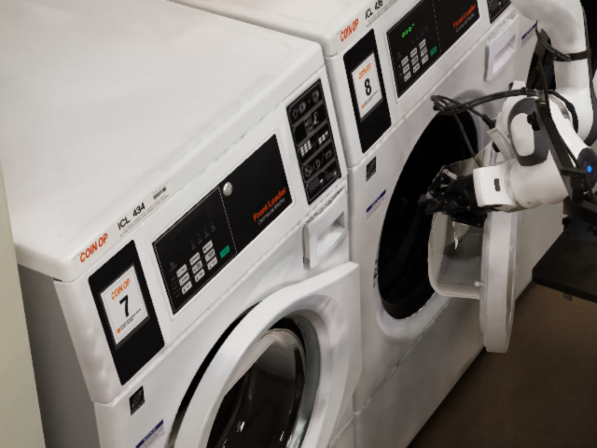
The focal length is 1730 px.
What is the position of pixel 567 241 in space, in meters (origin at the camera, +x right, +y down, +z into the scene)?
(0.472, 0.030, 3.028)

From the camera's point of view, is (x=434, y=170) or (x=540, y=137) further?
(x=434, y=170)

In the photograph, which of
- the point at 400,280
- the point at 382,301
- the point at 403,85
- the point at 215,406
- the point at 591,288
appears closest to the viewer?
the point at 215,406

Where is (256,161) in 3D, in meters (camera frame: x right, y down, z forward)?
(-0.066, -0.099, 2.748)

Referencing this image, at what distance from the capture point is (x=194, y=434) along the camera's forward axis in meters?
2.70

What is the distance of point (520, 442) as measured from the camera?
3.72m

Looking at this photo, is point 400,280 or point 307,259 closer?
point 307,259

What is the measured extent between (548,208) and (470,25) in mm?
864

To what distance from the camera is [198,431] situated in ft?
8.86

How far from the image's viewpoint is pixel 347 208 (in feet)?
9.89

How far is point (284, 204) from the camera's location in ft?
9.28

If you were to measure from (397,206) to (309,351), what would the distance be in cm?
73.0

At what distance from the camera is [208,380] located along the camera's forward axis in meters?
2.72

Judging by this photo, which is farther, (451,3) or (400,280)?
(400,280)

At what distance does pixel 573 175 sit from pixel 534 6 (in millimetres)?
460

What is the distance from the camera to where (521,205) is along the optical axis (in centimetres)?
285.2

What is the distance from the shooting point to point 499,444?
3713mm

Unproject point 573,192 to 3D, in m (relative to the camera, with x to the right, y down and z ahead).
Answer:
(0.384, -0.044, 2.416)

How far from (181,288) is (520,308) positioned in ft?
5.33

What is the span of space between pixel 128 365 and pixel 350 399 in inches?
28.91

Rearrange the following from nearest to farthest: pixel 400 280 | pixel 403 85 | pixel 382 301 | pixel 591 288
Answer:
1. pixel 591 288
2. pixel 403 85
3. pixel 382 301
4. pixel 400 280

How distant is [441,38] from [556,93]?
419 mm

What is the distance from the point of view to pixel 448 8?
126.36 inches
